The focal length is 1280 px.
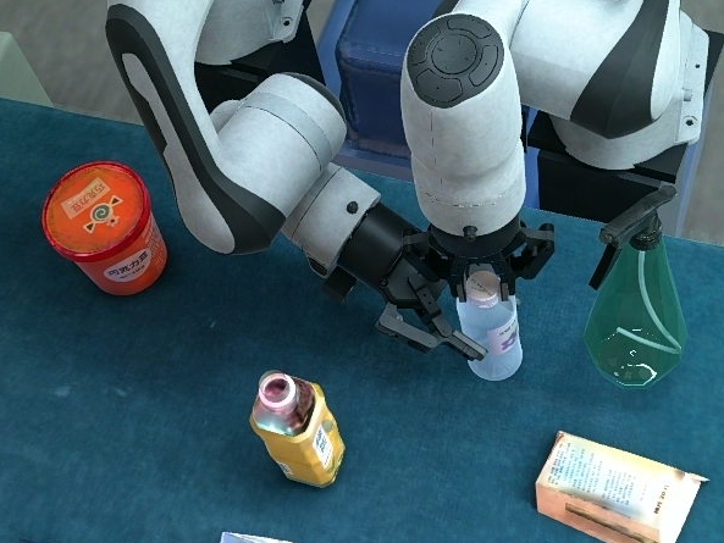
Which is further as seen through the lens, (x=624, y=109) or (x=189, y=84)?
(x=189, y=84)

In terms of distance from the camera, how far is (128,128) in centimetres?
154.9

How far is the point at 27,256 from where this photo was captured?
58.22 inches

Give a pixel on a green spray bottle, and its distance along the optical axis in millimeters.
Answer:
[648,298], 1141 millimeters

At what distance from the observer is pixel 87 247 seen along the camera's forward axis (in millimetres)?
1334

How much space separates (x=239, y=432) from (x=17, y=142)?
49.5cm

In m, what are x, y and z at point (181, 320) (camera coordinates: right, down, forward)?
(-0.198, 0.054, 1.408)

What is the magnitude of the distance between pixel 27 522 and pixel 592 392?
593 millimetres

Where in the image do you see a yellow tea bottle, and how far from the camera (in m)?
[296,449], 1.192 m

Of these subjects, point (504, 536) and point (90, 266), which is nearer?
point (504, 536)

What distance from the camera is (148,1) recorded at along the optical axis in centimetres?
99.9

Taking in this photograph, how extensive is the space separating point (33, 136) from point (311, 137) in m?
0.557

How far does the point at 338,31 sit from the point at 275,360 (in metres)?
0.800

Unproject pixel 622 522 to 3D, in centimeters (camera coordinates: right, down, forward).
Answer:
(24.4, 23.6, 120.8)

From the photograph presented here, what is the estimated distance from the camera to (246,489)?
1.301 metres

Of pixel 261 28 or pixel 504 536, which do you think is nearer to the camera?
pixel 504 536

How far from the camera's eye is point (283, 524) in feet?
4.191

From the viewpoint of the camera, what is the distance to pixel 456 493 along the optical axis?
126.7 centimetres

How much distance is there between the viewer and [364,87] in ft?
5.124
